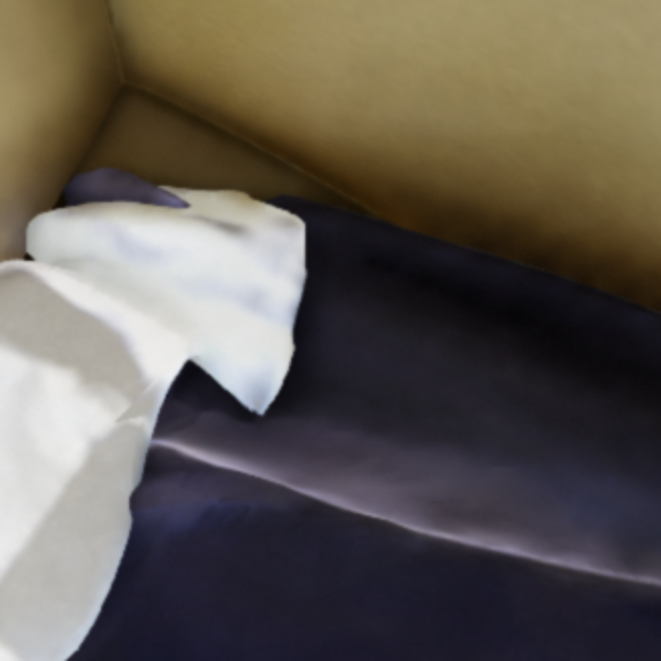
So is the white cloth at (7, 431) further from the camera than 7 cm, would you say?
yes
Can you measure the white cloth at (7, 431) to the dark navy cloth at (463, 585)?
Straight line: 11.5 cm.
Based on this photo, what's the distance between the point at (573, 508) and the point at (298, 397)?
9.4 cm
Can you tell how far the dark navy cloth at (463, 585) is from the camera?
I'd estimate 10.9 cm.
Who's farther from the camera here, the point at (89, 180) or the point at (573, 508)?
Farther: the point at (89, 180)
